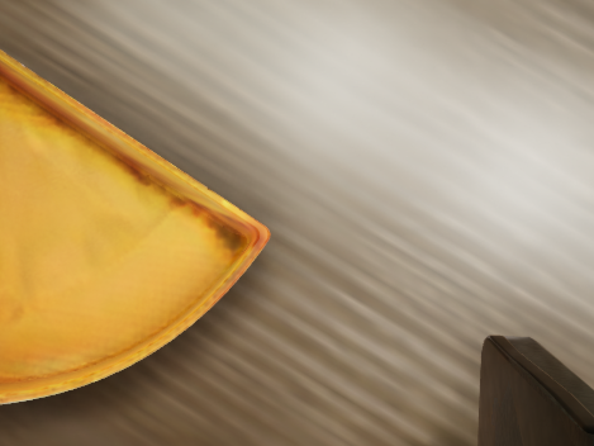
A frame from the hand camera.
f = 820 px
The orange wedge tray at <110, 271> sits five centimetres from the gripper's fingertips.
To reach the point at <554, 50>, the hand has to go right.
The gap from the gripper tips to the point at <237, 209> is around four centimetres.
In the pointing direction, the distance still to close between the jaws and the point at <554, 50> is six centimetres.
